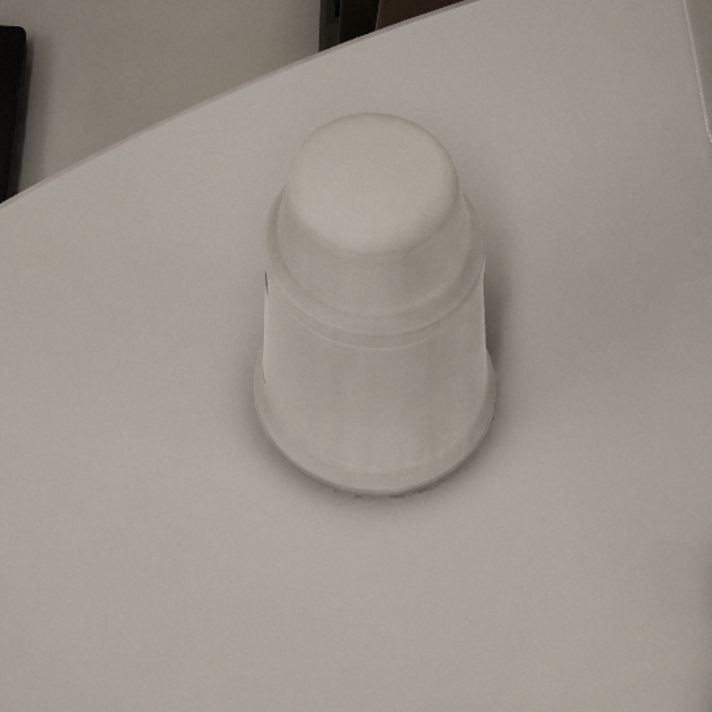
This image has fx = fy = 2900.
Operator: What is the distance between the camera and the white shaker at (356,304)?
Robot: The depth of the white shaker at (356,304) is 49.2 cm.
Operator: What is the distance between the camera and the surface at (599,44)?
Robot: The depth of the surface at (599,44) is 59.2 cm.
Operator: What is the distance between the camera and the surface at (440,185)?
Robot: The depth of the surface at (440,185) is 48.7 cm.
Operator: What is the distance between the camera and the surface at (38,327)?
Robot: The depth of the surface at (38,327) is 55.5 cm.
Operator: What is the distance between the camera and the surface at (653,62)?
Robot: The depth of the surface at (653,62) is 59.0 cm.
Operator: What is the distance between the camera and the surface at (37,209)?
Robot: The depth of the surface at (37,209) is 56.9 cm.
Operator: I'd like the distance from the camera to the surface at (359,594).
Robot: Measured from the camera, the surface at (359,594) is 52.8 cm away.
Operator: Checking: how far is the surface at (220,298) from my camera right now?
Robot: The z-distance from the camera to the surface at (220,298) is 55.9 cm.
